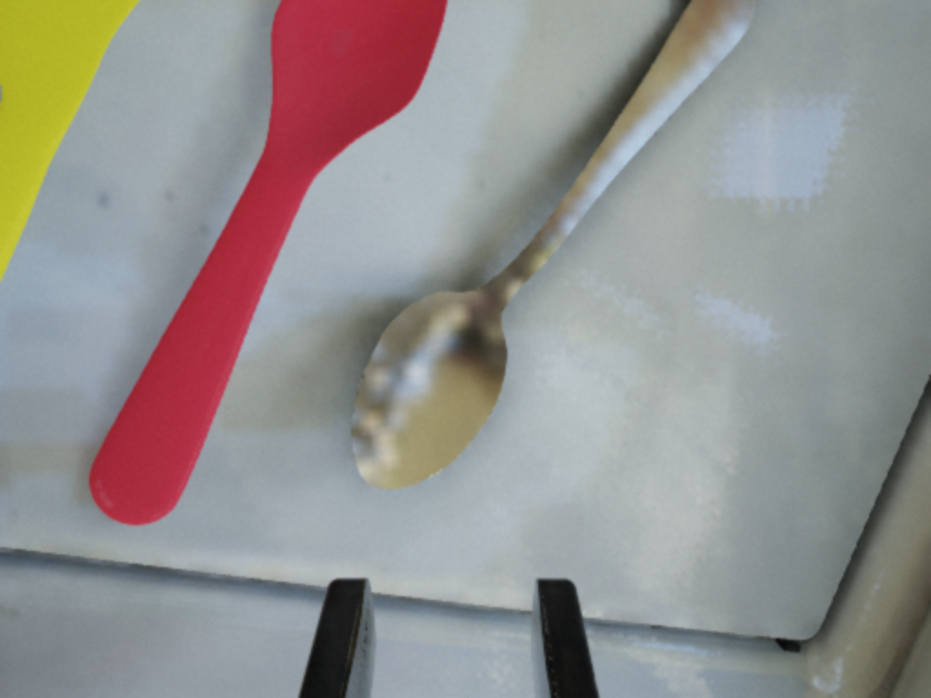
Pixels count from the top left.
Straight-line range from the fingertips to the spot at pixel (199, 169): 111 millimetres.
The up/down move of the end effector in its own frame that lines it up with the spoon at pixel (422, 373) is 18 millimetres up.
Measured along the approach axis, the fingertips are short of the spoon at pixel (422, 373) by 59 millimetres.
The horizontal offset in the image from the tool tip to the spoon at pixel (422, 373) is 9 millimetres to the left.
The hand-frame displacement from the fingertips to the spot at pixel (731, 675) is 105 millimetres to the right, 122 millimetres down and 68 millimetres forward.
